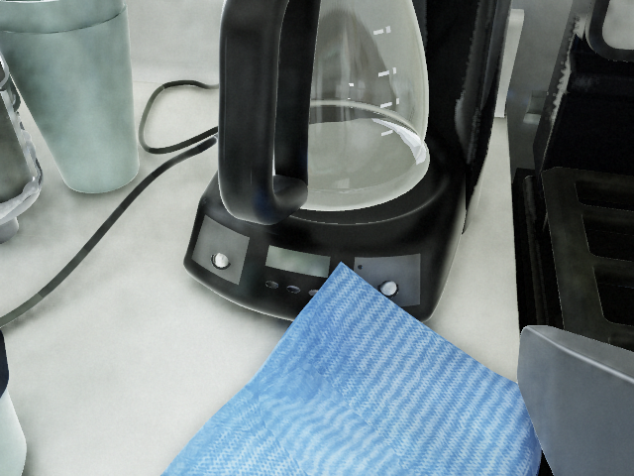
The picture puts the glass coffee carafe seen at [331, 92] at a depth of 29.9 cm.
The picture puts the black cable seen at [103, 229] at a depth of 34.8 cm.
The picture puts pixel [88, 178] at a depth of 41.6 cm.
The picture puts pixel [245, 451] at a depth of 26.0 cm.
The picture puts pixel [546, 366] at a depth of 8.1 cm.
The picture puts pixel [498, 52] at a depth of 34.6 cm.
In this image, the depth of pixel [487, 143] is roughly 39.2 cm.
